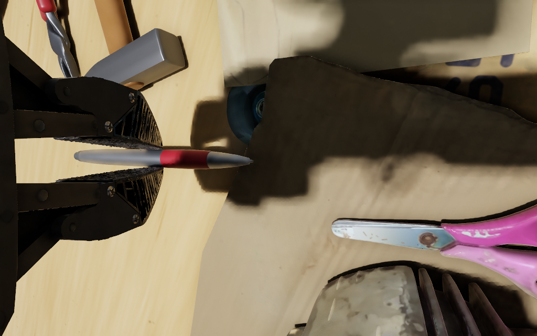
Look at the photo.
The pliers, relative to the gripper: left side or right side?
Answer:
Left
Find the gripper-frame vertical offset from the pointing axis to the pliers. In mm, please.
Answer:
Up by 104 millimetres
